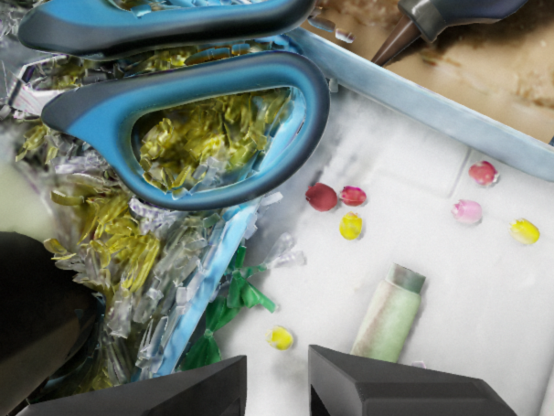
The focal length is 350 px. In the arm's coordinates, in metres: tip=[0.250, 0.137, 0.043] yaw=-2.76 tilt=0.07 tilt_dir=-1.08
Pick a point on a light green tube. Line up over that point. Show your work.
Light green tube: at (378, 325)
Where the gripper would land: (279, 350)
Error right in the image ≈ 0.035 m
Error up in the image ≈ 0.012 m
Image right, in the arm's axes = (cos(yaw), sin(yaw)) = (cos(-2.76), sin(-2.76)) = (-0.928, -0.372)
Image up, in the arm's axes = (-sin(yaw), cos(yaw)) = (0.372, -0.928)
Move = error right × image right + error up × image up = 0.035 × (-0.928, -0.372) + 0.012 × (0.372, -0.928) = (-0.028, -0.024) m
New position = tip + move = (0.250, 0.137) + (-0.028, -0.024) = (0.222, 0.113) m
Distance to move = √((-0.028)² + (-0.024)²) = 0.037 m
Lined up before moving (within 0.02 m)? 0.037 ≥ 0.02, so no
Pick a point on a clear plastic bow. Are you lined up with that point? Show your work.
Clear plastic bow: at (282, 245)
Where the gripper would land: (279, 350)
Error right in the image ≈ 0.001 m
Error up in the image ≈ 0.040 m
Image right, in the arm's axes = (cos(yaw), sin(yaw)) = (cos(-2.76), sin(-2.76)) = (-0.928, -0.372)
Image up, in the arm's axes = (-sin(yaw), cos(yaw)) = (0.372, -0.928)
Move = error right × image right + error up × image up = 0.001 × (-0.928, -0.372) + 0.040 × (0.372, -0.928) = (0.014, -0.037) m
New position = tip + move = (0.250, 0.137) + (0.014, -0.037) = (0.264, 0.100) m
Distance to move = √(0.014² + (-0.037)²) = 0.040 m
Lined up (within 0.02 m)? 0.040 ≥ 0.02, so no
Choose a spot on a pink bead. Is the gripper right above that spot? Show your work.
Pink bead: at (466, 212)
Where the gripper would land: (279, 350)
Error right in the image ≈ 0.068 m
Error up in the image ≈ 0.052 m
Image right, in the arm's axes = (cos(yaw), sin(yaw)) = (cos(-2.76), sin(-2.76)) = (-0.928, -0.372)
Image up, in the arm's axes = (-sin(yaw), cos(yaw)) = (0.372, -0.928)
Move = error right × image right + error up × image up = 0.068 × (-0.928, -0.372) + 0.052 × (0.372, -0.928) = (-0.044, -0.074) m
New position = tip + move = (0.250, 0.137) + (-0.044, -0.074) = (0.206, 0.063) m
Distance to move = √((-0.044)² + (-0.074)²) = 0.086 m
Lined up (within 0.02 m)? 0.086 ≥ 0.02, so no
